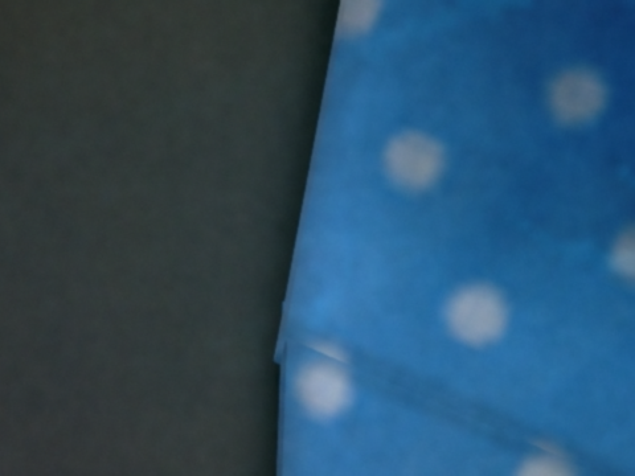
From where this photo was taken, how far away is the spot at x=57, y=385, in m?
0.128
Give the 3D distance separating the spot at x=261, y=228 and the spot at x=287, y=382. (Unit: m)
0.025
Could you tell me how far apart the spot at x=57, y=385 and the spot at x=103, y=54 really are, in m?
0.057
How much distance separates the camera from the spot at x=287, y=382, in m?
0.120
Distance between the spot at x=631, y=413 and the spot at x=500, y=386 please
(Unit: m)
0.019
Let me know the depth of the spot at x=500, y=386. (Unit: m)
0.117
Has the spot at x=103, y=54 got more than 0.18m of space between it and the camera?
no
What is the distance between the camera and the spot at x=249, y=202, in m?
0.125
